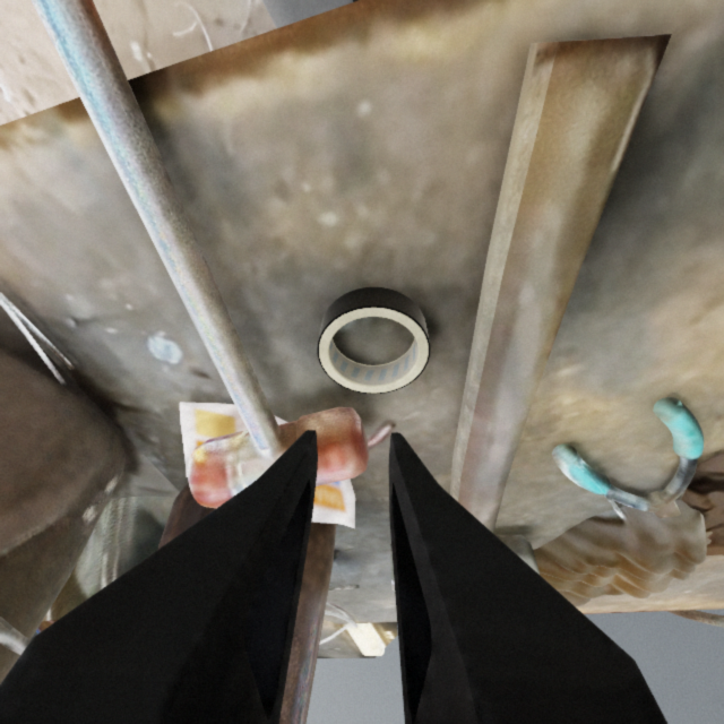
Looking at this photo, what's the depth of the spot at pixel (241, 670)? Measure in inches. -> 2.1 inches
What's the depth of the teal handled pliers near (694, 440) in this frame? Measure in inches. -> 7.2 inches
I'd like to know which is nearer the camera: the spot at pixel (501, 386) or the red headed mallet near (84, 43). -> the red headed mallet near (84, 43)
